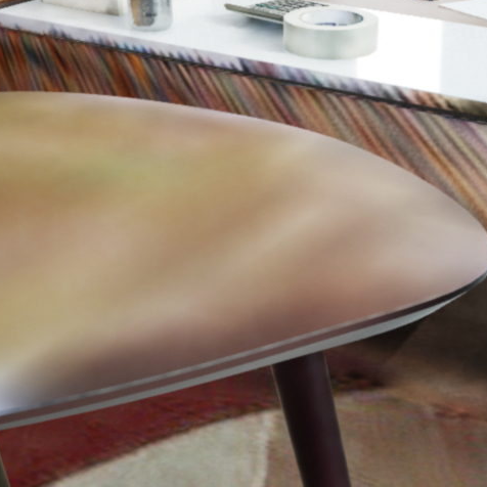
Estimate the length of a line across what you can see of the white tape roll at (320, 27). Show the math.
Actual span ≈ 11.5 cm
Opposite edges: (283, 33), (378, 33)
Span in the image = 378 - 283 = 95 px
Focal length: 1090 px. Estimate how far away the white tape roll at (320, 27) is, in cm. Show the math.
Distance = focal length * actual span / span in the image = 1090 * 11.5 / 95 = 131.9 cm
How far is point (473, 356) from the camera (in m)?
1.45
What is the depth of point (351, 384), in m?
1.38
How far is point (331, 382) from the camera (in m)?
1.39
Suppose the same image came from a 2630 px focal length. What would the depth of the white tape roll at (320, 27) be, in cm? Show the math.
Distance = focal length * actual span / span in the image = 2630 * 11.5 / 95 = 318.4 cm
